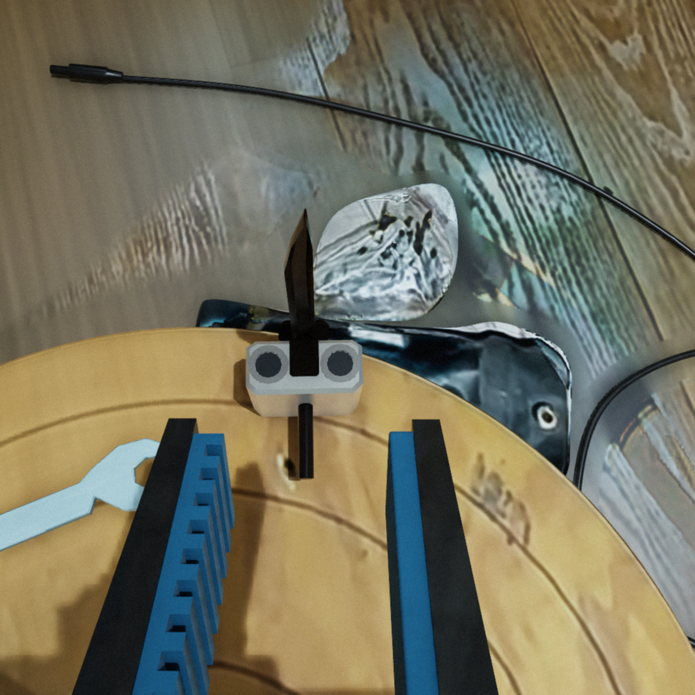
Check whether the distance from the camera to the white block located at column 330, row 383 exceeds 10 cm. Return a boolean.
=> true
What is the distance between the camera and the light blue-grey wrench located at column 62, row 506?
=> 24.8 cm
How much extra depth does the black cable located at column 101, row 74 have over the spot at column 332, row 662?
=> 22.5 cm
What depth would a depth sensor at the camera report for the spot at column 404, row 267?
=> 43.2 cm
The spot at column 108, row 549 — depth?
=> 24.9 cm
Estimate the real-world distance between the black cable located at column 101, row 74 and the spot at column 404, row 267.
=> 22.4 cm
